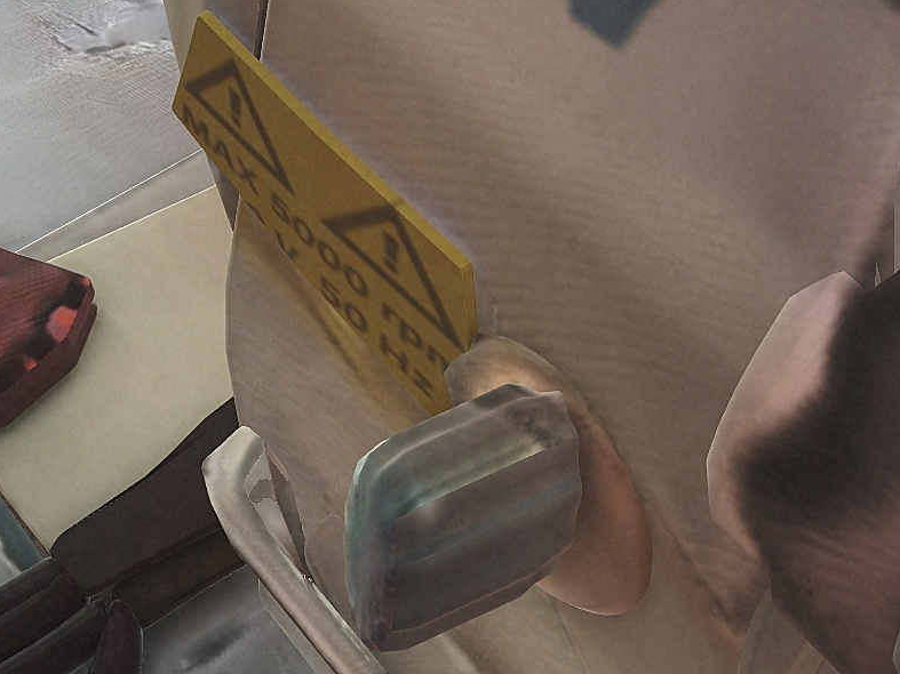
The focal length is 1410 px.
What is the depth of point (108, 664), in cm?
29.0
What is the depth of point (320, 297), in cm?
21.7
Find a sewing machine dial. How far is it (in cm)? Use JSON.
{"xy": [437, 562], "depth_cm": 15.5}
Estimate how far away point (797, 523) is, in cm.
14.1
